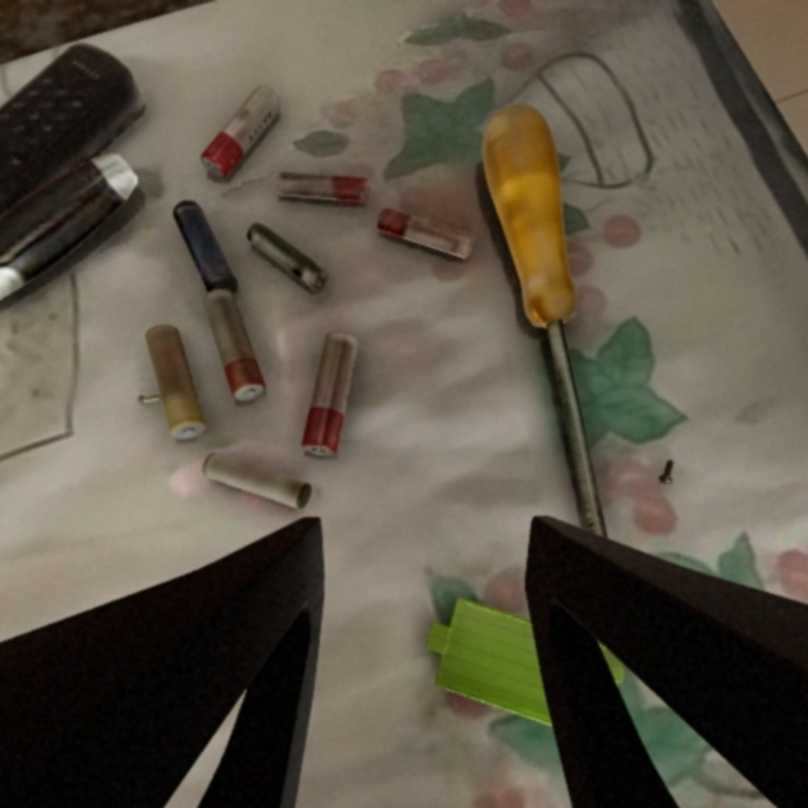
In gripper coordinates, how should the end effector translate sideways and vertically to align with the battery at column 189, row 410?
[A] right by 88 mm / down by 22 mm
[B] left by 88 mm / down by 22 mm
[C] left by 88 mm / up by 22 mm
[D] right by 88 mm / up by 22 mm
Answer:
[B]
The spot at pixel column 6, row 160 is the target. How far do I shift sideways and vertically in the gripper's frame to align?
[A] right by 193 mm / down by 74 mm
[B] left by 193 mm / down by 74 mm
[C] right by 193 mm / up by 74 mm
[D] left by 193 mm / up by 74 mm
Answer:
[D]
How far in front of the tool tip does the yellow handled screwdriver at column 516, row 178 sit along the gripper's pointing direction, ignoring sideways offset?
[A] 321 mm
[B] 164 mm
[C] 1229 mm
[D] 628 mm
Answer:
[B]
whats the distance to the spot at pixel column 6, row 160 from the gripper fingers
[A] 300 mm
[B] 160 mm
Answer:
[A]
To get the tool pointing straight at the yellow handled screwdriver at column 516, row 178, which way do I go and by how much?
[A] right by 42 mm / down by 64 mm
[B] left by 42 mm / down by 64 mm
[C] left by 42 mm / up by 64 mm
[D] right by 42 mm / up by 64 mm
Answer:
[D]
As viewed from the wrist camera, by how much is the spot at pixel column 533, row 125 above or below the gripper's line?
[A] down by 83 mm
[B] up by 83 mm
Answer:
[B]
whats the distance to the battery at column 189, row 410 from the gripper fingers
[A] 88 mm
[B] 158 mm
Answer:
[B]
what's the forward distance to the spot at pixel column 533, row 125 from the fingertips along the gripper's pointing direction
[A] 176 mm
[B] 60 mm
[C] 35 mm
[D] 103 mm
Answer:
[A]
